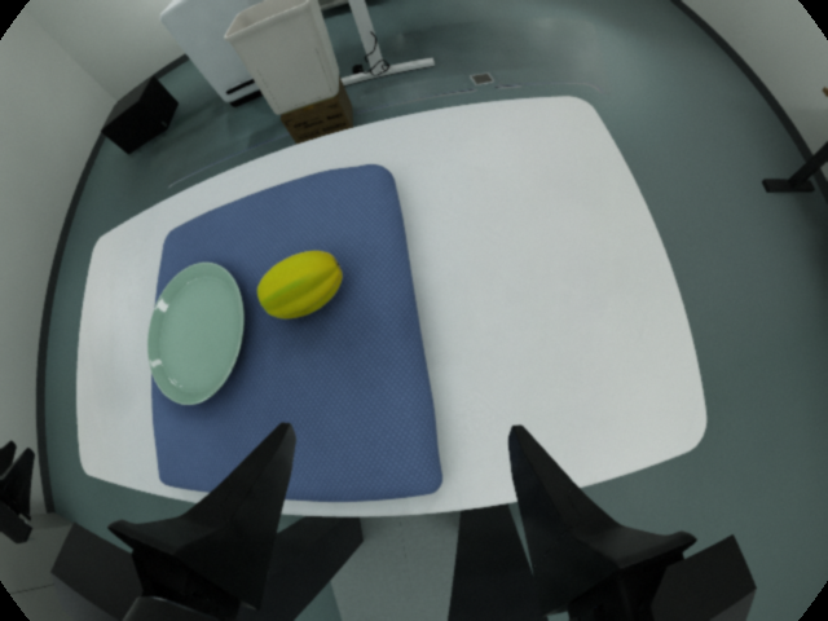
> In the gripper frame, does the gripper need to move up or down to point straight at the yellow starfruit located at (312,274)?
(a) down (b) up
a
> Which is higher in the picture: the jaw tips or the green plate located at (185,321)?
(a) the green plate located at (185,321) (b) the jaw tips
a
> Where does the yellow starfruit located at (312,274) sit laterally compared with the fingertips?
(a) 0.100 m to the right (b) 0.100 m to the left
b
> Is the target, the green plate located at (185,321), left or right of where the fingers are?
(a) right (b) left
b
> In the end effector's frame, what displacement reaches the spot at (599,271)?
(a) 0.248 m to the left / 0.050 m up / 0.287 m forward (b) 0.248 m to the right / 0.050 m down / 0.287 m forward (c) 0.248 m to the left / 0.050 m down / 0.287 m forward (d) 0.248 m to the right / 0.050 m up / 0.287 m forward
b
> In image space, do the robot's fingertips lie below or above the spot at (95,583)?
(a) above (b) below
a
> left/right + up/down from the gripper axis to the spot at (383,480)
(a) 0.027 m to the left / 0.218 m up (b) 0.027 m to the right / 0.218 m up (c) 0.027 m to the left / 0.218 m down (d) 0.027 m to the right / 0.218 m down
c
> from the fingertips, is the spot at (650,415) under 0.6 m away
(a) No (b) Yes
b
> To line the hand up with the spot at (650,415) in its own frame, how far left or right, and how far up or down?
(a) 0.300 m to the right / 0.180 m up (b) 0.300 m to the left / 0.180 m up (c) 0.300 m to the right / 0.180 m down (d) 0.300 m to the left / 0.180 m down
c
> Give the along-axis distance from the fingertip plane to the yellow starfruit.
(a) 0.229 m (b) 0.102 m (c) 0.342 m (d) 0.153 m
a
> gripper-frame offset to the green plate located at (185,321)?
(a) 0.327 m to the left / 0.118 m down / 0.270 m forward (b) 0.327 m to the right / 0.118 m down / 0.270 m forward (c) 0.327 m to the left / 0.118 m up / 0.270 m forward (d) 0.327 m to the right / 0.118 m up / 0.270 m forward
a
